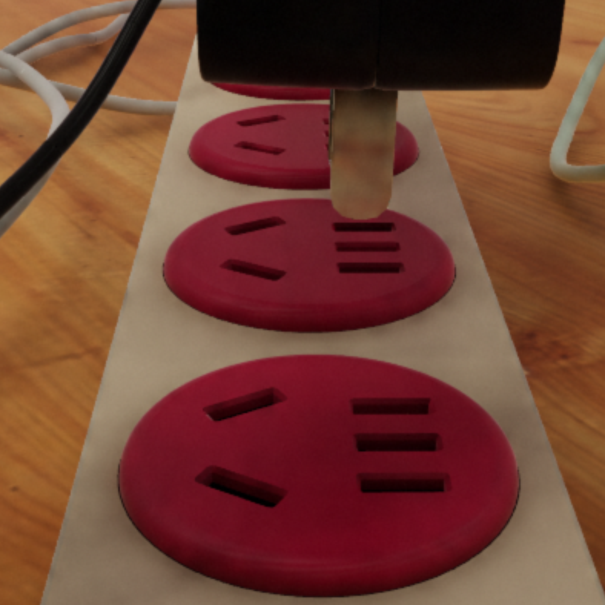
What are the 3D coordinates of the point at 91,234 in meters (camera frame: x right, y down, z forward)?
(-0.042, -0.014, 0.231)

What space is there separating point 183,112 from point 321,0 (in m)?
0.112

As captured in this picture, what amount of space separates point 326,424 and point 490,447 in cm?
1.6

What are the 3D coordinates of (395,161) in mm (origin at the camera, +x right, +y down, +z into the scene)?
(14, -21, 177)

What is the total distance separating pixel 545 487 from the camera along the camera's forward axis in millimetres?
104

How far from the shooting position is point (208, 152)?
0.588ft

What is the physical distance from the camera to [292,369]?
0.119 metres

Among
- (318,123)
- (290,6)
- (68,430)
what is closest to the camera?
(290,6)

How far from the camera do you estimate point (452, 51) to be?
0.097 metres

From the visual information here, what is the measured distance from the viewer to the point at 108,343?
19.0 cm

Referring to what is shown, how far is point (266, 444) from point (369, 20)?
0.127 feet

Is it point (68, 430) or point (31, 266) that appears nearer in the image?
point (68, 430)

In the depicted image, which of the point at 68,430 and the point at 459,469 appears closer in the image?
the point at 459,469

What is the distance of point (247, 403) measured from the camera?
114 millimetres

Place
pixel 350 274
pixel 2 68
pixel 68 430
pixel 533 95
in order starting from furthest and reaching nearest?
1. pixel 533 95
2. pixel 2 68
3. pixel 68 430
4. pixel 350 274

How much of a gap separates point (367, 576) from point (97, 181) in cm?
18.1

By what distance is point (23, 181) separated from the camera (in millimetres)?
178

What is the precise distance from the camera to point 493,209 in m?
0.244

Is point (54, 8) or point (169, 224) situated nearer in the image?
point (169, 224)

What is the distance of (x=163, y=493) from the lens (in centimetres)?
9.9

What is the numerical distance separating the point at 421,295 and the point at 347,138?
27 millimetres

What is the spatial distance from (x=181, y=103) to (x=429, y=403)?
0.368 ft

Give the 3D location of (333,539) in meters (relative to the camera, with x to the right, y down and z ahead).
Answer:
(0.003, 0.019, 0.094)
